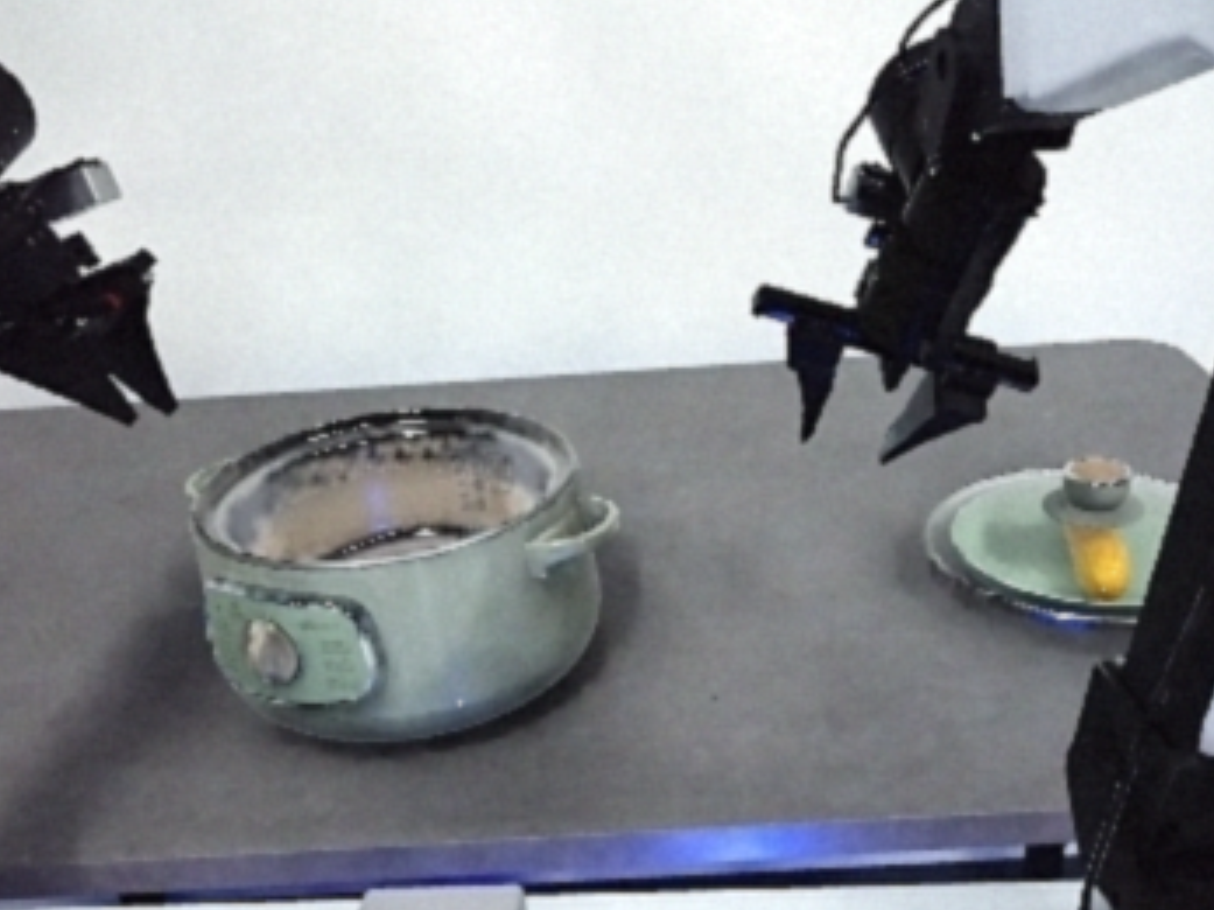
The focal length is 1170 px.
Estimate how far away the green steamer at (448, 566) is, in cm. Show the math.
True span ≈ 23.4 cm
Endpoints: (203, 607), (608, 541)
Span in the image = √((608 − 203)² + (607 − 541)²) = 410 px
Distance from the camera = focal length × true span ÷ span in the image = 1170 × 23.4 ÷ 410 = 66.8 cm
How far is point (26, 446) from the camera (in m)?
1.211
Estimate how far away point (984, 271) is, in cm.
56.7
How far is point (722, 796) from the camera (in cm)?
65.7
